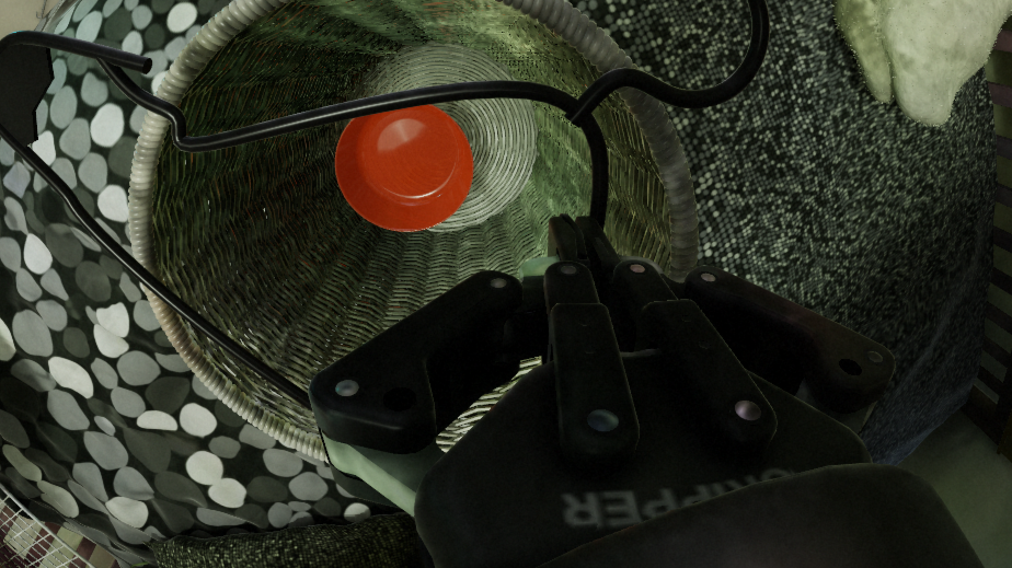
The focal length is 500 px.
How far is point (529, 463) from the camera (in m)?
0.07
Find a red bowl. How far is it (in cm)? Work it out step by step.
Location: (375, 155)
Opposite edges: (338, 183), (472, 158)
Span in pixels = sqrt((472 - 338)**2 + (183 - 158)**2) = 136 px
True span ~ 11.8 cm
Distance from the camera = focal length * true span / span in pixels = 500 * 11.8 / 136 = 43.4 cm
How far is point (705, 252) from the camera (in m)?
0.54
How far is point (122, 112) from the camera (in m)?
0.39
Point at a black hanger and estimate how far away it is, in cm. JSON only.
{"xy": [8, 74], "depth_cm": 12.8}
